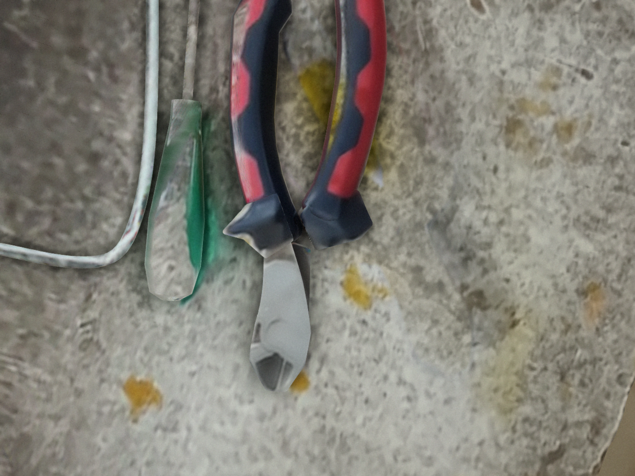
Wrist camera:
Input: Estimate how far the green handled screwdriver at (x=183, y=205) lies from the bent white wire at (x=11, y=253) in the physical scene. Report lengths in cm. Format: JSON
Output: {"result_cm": 8.2}
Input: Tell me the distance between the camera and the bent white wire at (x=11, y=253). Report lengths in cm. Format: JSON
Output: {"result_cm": 29.3}
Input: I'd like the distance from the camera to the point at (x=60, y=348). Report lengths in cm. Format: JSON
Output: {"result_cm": 30.5}
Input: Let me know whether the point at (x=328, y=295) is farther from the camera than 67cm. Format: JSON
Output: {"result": false}
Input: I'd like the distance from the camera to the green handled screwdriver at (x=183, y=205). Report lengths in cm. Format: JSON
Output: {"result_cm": 27.7}
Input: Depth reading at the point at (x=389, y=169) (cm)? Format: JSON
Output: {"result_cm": 29.5}
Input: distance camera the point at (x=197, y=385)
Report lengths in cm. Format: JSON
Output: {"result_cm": 30.5}
